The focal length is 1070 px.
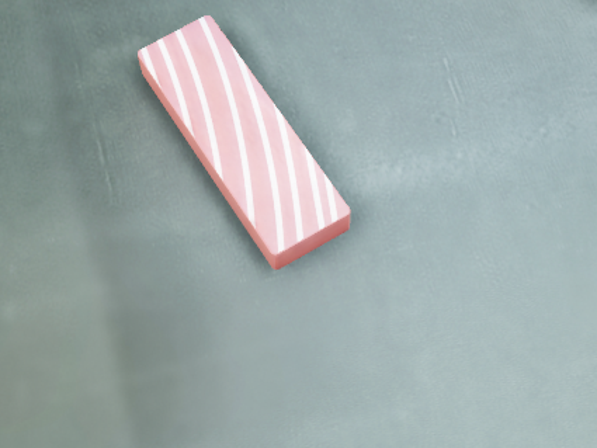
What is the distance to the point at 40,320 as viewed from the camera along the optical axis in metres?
0.283

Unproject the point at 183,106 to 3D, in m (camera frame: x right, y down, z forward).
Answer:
(-0.032, -0.033, 0.299)

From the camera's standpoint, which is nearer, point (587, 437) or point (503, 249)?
point (587, 437)

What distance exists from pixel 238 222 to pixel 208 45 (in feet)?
0.173

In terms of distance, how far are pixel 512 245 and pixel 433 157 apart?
0.110ft

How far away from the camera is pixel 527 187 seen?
30.1cm

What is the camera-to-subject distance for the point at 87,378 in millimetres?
277

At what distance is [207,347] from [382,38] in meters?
0.109

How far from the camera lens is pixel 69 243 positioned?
0.960 feet

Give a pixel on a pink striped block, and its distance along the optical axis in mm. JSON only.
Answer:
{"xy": [297, 221], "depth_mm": 285}

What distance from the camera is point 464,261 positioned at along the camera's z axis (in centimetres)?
29.1

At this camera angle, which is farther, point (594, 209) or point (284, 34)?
point (284, 34)

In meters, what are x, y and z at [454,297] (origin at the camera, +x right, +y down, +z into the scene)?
(0.042, 0.020, 0.287)

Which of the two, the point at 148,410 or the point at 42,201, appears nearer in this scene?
the point at 148,410

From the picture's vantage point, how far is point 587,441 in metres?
0.271

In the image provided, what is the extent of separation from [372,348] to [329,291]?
0.065 feet

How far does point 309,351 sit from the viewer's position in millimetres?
280

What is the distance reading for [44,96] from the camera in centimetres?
31.2
